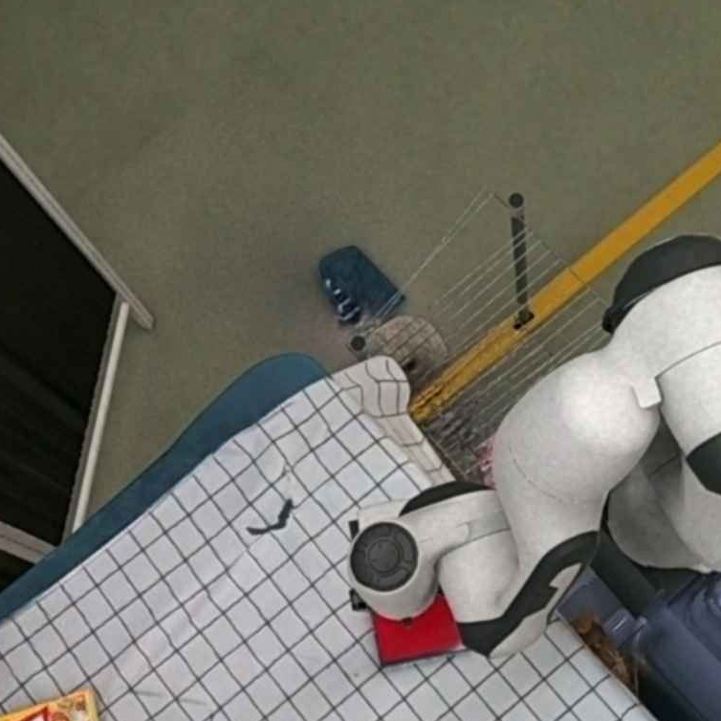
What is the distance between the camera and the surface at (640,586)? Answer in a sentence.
I'd estimate 5.6 ft.

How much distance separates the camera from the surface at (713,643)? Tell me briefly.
Estimated at 5.7 ft.

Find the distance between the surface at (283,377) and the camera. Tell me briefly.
5.8 ft from the camera.

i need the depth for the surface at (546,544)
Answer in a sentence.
The depth is 3.7 ft.

